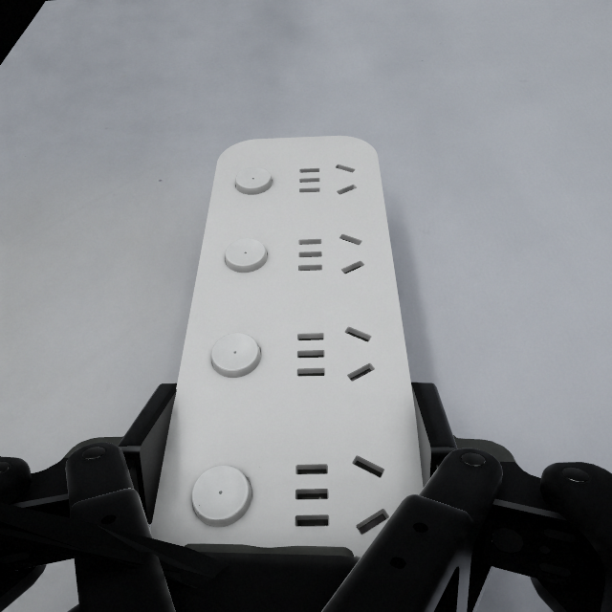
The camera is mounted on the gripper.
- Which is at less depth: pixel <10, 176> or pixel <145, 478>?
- Pixel <145, 478> sits closer.
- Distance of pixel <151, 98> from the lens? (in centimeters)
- Close to 35 cm.
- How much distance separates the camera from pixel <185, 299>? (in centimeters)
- The depth is 24 cm.
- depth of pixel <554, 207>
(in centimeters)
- That's 26 cm.
